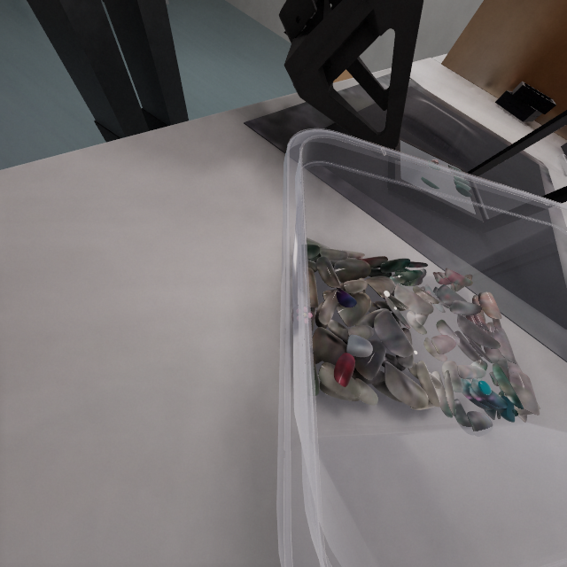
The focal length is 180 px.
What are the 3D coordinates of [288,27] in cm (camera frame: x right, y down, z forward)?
(0.3, -15.3, 10.5)

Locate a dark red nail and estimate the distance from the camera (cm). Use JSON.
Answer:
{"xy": [343, 377], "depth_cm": 6.7}

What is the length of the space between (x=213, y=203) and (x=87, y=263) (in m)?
0.066

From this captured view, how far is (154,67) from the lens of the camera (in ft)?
0.938

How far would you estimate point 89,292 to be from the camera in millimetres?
71

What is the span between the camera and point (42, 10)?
21.0 centimetres

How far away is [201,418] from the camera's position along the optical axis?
6.3 cm

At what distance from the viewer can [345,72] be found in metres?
1.104

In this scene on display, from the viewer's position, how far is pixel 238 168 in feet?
0.406

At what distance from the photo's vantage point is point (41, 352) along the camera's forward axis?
0.060 meters

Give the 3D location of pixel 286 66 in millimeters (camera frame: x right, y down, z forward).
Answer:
(2, -128, 104)

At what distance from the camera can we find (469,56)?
514 mm

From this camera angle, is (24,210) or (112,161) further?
(112,161)

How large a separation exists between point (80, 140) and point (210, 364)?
172.2cm

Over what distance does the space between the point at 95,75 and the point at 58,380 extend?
1.342 feet

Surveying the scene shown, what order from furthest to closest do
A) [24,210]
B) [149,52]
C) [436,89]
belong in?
[436,89], [149,52], [24,210]

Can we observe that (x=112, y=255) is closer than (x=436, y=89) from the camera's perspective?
Yes

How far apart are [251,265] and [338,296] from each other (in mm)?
48

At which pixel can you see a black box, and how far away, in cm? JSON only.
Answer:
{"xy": [505, 102], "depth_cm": 46.6}
